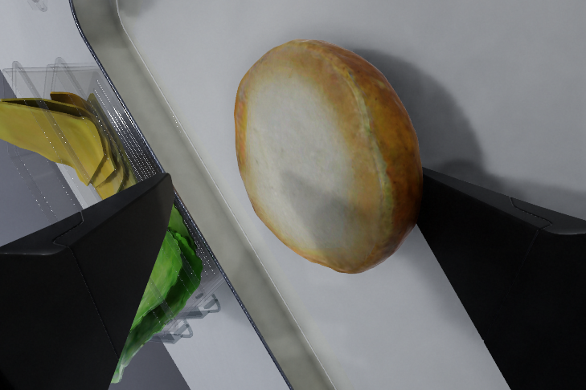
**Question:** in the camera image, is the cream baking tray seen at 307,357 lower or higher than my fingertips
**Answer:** lower

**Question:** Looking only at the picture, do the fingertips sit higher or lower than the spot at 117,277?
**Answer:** higher

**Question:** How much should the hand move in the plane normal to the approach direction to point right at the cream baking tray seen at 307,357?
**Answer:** right by 1.9 centimetres / down by 16.5 centimetres

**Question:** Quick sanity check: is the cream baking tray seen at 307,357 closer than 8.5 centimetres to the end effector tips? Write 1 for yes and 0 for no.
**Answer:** 0

